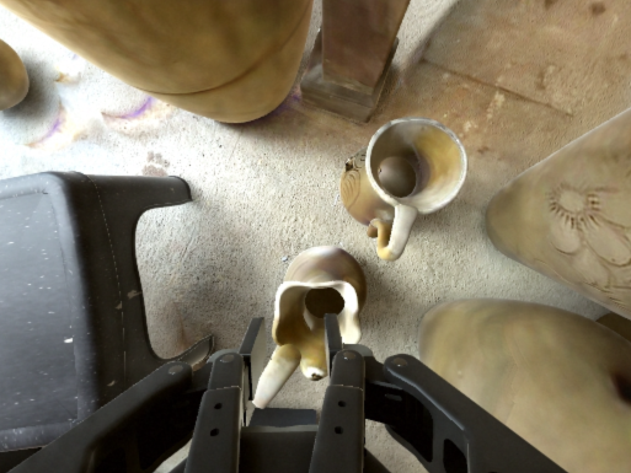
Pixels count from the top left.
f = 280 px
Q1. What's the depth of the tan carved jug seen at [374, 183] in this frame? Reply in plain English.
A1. I'd estimate 356 mm.

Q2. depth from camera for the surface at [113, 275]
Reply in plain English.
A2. Its depth is about 363 mm.

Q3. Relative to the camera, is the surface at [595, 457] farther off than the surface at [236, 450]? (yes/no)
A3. Yes.

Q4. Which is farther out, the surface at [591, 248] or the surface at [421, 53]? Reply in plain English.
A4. I'd go with the surface at [421, 53].

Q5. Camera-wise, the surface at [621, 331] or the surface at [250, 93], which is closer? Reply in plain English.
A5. Going with the surface at [250, 93].

